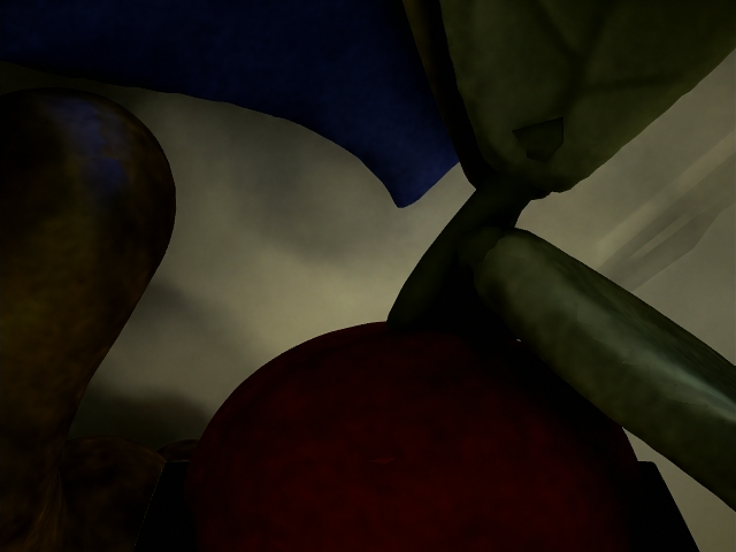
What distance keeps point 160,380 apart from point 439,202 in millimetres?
79

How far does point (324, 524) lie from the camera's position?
0.405ft

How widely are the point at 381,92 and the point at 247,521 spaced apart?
0.249ft

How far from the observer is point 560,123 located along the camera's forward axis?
0.124 meters

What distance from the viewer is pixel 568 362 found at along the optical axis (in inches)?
4.96

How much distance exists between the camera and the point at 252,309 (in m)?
0.207

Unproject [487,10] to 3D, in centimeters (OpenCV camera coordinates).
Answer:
(1.6, -3.5, 11.8)

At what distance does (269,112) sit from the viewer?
0.498 ft

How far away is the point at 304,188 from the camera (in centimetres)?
18.7

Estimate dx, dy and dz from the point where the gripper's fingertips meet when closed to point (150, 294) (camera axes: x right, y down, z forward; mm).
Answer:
(-55, -33, 22)

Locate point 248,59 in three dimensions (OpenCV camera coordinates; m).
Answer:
(-0.019, -0.035, 0.143)

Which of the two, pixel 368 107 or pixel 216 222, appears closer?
pixel 368 107

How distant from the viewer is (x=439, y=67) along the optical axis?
0.134 m

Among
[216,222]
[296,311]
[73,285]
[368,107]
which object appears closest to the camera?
[73,285]

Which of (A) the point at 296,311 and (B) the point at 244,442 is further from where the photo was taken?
(A) the point at 296,311

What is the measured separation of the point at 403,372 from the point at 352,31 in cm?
5.7

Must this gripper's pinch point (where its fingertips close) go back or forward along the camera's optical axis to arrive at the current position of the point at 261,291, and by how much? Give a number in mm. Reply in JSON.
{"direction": "forward", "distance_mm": 33}

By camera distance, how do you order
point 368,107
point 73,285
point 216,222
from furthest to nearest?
point 216,222
point 368,107
point 73,285

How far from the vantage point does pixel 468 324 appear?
14.6cm

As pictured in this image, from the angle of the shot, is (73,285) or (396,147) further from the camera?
(396,147)

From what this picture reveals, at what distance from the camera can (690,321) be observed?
0.224 meters

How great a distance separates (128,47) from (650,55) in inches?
3.00

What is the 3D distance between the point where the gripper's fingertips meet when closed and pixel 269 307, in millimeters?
57

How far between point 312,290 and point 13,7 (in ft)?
0.333

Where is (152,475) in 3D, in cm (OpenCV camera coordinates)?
(-4.6, 4.2, 18.7)

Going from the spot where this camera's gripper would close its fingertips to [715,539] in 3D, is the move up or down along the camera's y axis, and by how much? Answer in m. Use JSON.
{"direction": "down", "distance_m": 0.026}

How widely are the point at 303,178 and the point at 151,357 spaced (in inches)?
2.29
